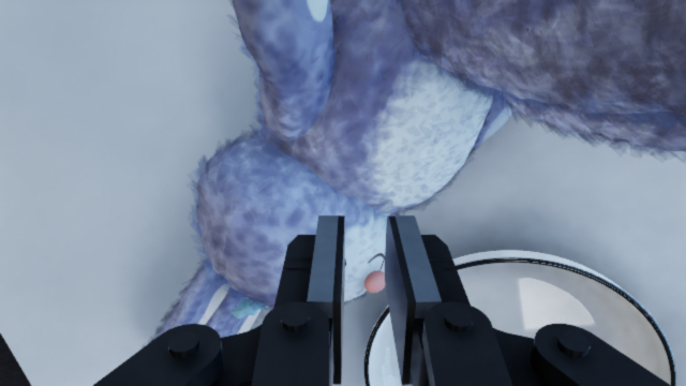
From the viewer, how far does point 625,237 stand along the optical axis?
29.6cm

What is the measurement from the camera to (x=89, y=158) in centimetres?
34.6

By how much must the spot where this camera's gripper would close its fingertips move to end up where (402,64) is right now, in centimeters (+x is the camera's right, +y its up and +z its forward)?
(1.6, 6.5, 5.9)

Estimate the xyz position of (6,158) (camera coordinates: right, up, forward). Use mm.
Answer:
(-238, 25, 360)

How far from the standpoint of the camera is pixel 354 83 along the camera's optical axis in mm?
195

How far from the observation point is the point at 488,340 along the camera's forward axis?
8.7 centimetres

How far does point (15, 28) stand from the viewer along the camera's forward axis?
1.046ft

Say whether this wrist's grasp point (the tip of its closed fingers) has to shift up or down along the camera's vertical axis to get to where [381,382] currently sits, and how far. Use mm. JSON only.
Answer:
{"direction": "down", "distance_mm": 111}

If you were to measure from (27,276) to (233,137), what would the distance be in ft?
0.730

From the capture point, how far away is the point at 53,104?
1.100 feet

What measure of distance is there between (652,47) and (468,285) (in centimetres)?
22.5

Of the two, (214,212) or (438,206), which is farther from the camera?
(438,206)

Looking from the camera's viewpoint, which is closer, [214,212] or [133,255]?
[214,212]

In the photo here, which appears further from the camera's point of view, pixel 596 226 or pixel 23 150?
pixel 23 150

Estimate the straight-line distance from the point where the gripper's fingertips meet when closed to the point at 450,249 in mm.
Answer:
202

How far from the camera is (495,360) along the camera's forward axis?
0.272 feet

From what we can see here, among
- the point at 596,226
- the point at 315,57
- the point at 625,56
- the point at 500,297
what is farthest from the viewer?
the point at 500,297

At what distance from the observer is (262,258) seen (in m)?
0.212

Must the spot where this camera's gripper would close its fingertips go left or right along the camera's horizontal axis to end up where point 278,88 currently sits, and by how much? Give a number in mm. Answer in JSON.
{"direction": "left", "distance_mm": 29}

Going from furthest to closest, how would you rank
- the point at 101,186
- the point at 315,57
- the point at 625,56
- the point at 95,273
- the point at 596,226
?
the point at 95,273 → the point at 101,186 → the point at 596,226 → the point at 315,57 → the point at 625,56

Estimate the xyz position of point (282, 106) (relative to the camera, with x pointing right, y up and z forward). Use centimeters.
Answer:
(-2.3, 3.2, 19.0)

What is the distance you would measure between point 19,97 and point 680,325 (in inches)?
17.59

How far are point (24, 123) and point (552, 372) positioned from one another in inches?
14.63

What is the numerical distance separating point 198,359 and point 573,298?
11.16 inches

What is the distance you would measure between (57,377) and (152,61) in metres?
0.307

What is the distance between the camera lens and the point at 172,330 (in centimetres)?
8.9

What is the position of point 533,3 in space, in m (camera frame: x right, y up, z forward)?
(0.052, 0.051, 0.138)
